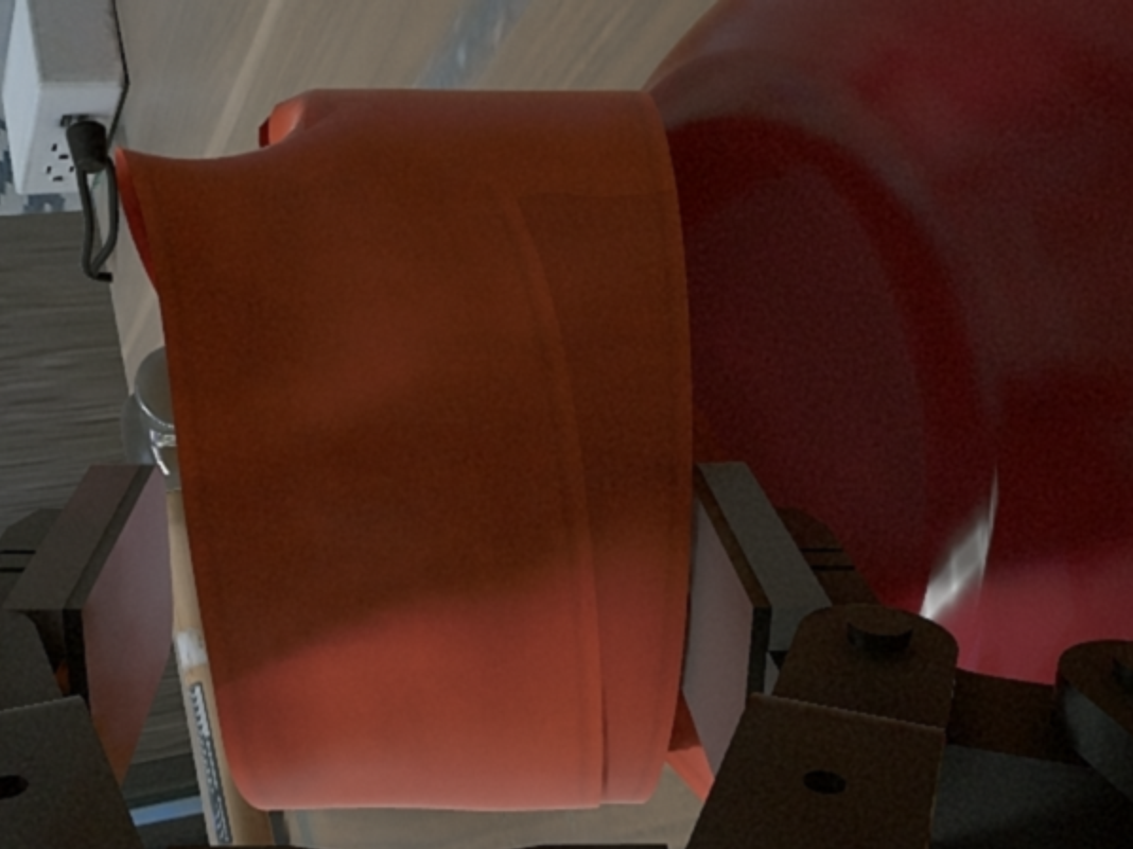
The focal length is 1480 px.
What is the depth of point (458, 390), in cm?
14.3
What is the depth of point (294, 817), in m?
0.652
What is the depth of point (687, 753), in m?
0.197
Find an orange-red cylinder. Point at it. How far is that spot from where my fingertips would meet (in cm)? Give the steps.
Where the fingertips would meet: pixel (420, 558), depth: about 15.6 cm
Orange-red cylinder: pixel (411, 439), depth: about 14.3 cm
Forward = object depth - fingertip depth = 14.3 - 15.6 = -1.3 cm
Right of the fingertips: about -0.1 cm
Down from the fingertips: about -1.2 cm
Distance = sqrt(forward^2 + right^2 + down^2) = sqrt((-1.3)^2 + (-0.1)^2 + (-1.2)^2) = 1.8 cm
